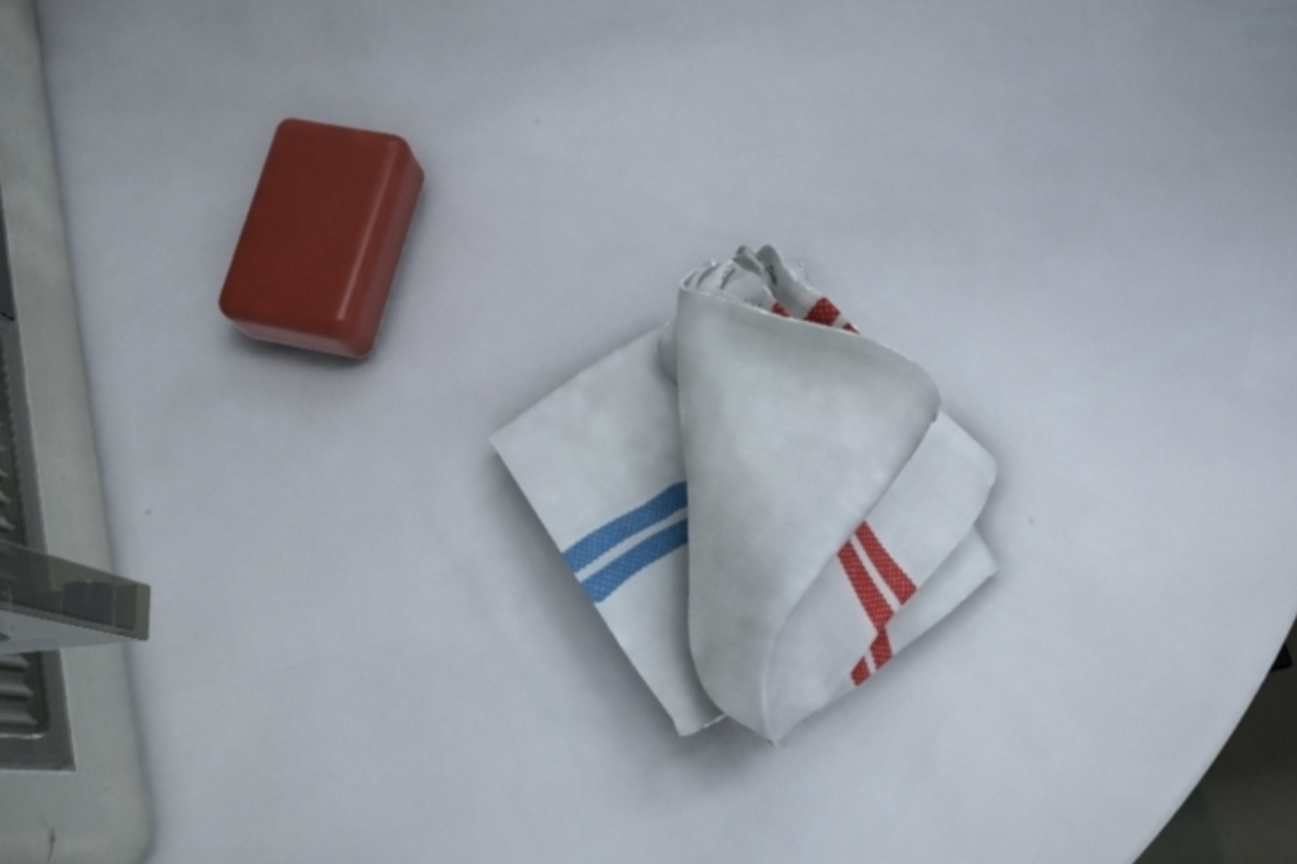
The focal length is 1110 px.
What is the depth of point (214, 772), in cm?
47.4
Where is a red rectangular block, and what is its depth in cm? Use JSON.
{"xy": [326, 299], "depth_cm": 48.1}
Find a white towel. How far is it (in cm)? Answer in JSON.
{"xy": [796, 540], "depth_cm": 35.4}
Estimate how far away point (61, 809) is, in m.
0.417
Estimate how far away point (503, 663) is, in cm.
47.3
